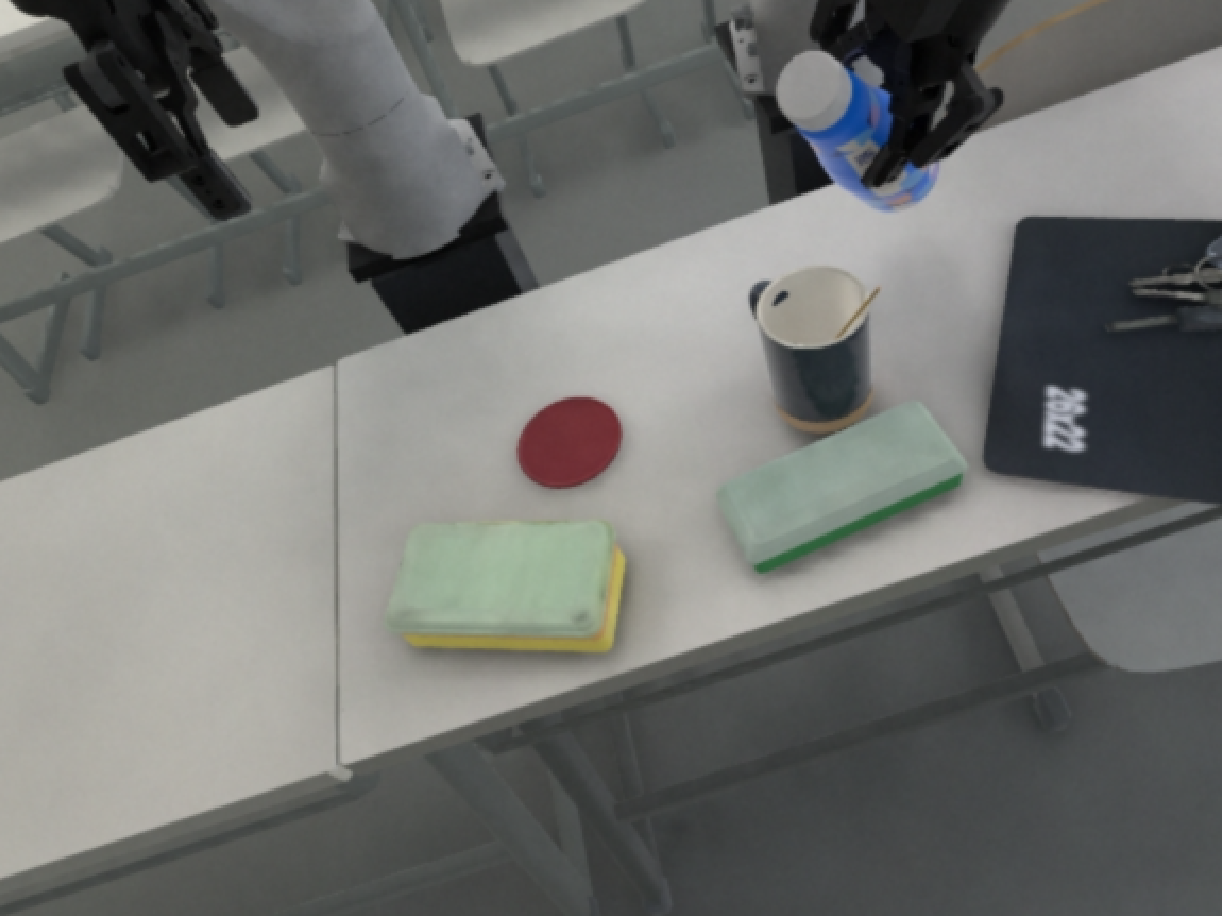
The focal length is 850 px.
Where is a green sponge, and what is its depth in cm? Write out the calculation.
Location: (838, 498)
Opposite edges: (733, 532), (947, 437)
Size in the image = sqrt((947 - 733)**2 + (532 - 437)**2) = 234 px
True size ~ 16.1 cm
Depth = focal length * true size / size in the image = 850 * 16.1 / 234 = 58.5 cm
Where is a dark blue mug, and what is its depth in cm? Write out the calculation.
Location: (802, 360)
Opposite edges: (765, 362), (871, 336)
Size in the image = sqrt((871 - 765)**2 + (362 - 336)**2) = 109 px
True size ~ 7.5 cm
Depth = focal length * true size / size in the image = 850 * 7.5 / 109 = 58.5 cm
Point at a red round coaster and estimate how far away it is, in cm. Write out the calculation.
Location: (551, 460)
Opposite edges: (520, 466), (618, 418)
Size in the image = sqrt((618 - 520)**2 + (466 - 418)**2) = 109 px
True size ~ 8.9 cm
Depth = focal length * true size / size in the image = 850 * 8.9 / 109 = 69.4 cm
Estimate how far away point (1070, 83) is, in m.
0.84
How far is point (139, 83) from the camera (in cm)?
39.4
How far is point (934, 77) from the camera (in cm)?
48.8
